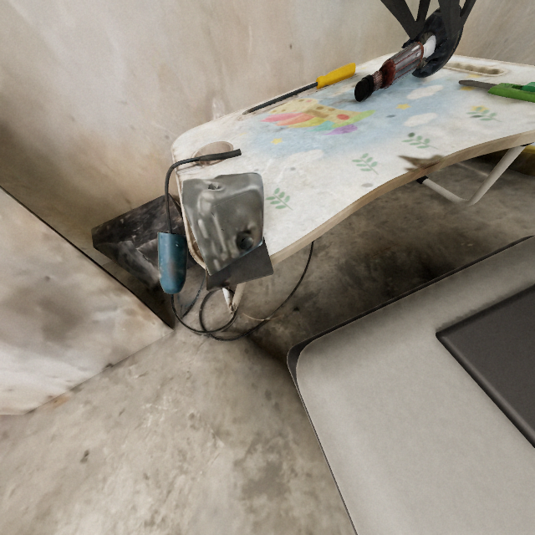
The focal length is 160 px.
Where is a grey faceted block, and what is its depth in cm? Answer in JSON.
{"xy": [231, 198], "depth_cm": 11.5}
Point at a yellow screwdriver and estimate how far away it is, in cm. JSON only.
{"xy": [351, 67], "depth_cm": 33.0}
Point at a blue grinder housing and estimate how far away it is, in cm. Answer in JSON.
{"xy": [175, 253], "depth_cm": 31.4}
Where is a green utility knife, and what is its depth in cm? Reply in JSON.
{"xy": [506, 89], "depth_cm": 22.1}
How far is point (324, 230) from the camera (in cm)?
17.6
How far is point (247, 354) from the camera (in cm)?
34.4
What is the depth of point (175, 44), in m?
0.27
